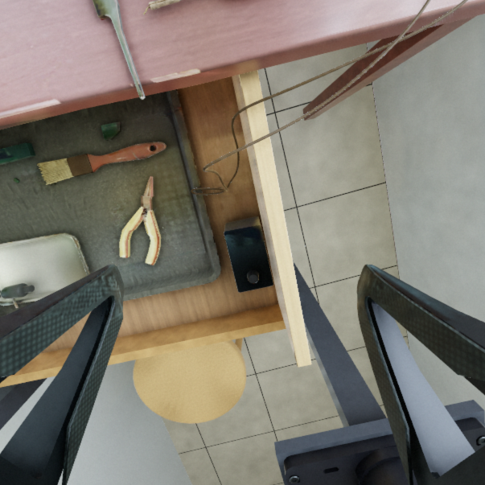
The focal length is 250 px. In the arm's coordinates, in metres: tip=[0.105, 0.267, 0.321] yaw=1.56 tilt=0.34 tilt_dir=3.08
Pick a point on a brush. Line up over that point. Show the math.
Brush: at (53, 168)
Going straight down, the gripper lands at: (238, 197)
Error right in the image ≈ -0.249 m
Error up in the image ≈ 0.041 m
Image right, in the arm's axes = (cos(yaw), sin(yaw)) = (cos(1.56), sin(1.56)) = (0.011, 1.000)
Image up, in the arm's axes = (-sin(yaw), cos(yaw)) = (-1.000, 0.011)
Move = error right × image right + error up × image up = -0.249 × (0.011, 1.000) + 0.041 × (-1.000, 0.011) = (-0.044, -0.249) m
Goal = tip + move = (0.105, 0.267) + (-0.044, -0.249) = (0.061, 0.018) m
Length of the move = √((-0.044)² + (-0.249)²) = 0.253 m
Lined up to begin with (within 0.02 m)? 0.253 ≥ 0.02, so no
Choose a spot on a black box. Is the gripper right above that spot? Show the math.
Black box: at (246, 272)
Going straight down, the gripper lands at: (238, 197)
Error right in the image ≈ 0.010 m
Error up in the image ≈ -0.094 m
Image right, in the arm's axes = (cos(yaw), sin(yaw)) = (cos(1.56), sin(1.56)) = (0.011, 1.000)
Image up, in the arm's axes = (-sin(yaw), cos(yaw)) = (-1.000, 0.011)
Move = error right × image right + error up × image up = 0.010 × (0.011, 1.000) + (-0.094) × (-1.000, 0.011) = (0.094, 0.009) m
Goal = tip + move = (0.105, 0.267) + (0.094, 0.009) = (0.199, 0.276) m
Length of the move = √(0.094² + 0.009²) = 0.094 m
Lined up (within 0.02 m)? 0.094 ≥ 0.02, so no
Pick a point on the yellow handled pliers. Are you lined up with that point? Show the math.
Yellow handled pliers: at (147, 214)
Going straight down, the gripper lands at: (238, 197)
Error right in the image ≈ -0.129 m
Error up in the image ≈ -0.022 m
Image right, in the arm's axes = (cos(yaw), sin(yaw)) = (cos(1.56), sin(1.56)) = (0.011, 1.000)
Image up, in the arm's axes = (-sin(yaw), cos(yaw)) = (-1.000, 0.011)
Move = error right × image right + error up × image up = -0.129 × (0.011, 1.000) + (-0.022) × (-1.000, 0.011) = (0.021, -0.129) m
Goal = tip + move = (0.105, 0.267) + (0.021, -0.129) = (0.126, 0.138) m
Length of the move = √(0.021² + (-0.129)²) = 0.131 m
Lined up (within 0.02 m)? 0.131 ≥ 0.02, so no
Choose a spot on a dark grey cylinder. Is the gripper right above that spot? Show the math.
Dark grey cylinder: at (8, 294)
Going straight down, the gripper lands at: (238, 197)
Error right in the image ≈ -0.335 m
Error up in the image ≈ -0.137 m
Image right, in the arm's axes = (cos(yaw), sin(yaw)) = (cos(1.56), sin(1.56)) = (0.011, 1.000)
Image up, in the arm's axes = (-sin(yaw), cos(yaw)) = (-1.000, 0.011)
Move = error right × image right + error up × image up = -0.335 × (0.011, 1.000) + (-0.137) × (-1.000, 0.011) = (0.133, -0.337) m
Goal = tip + move = (0.105, 0.267) + (0.133, -0.337) = (0.238, -0.070) m
Length of the move = √(0.133² + (-0.337)²) = 0.362 m
Lined up (within 0.02 m)? 0.362 ≥ 0.02, so no
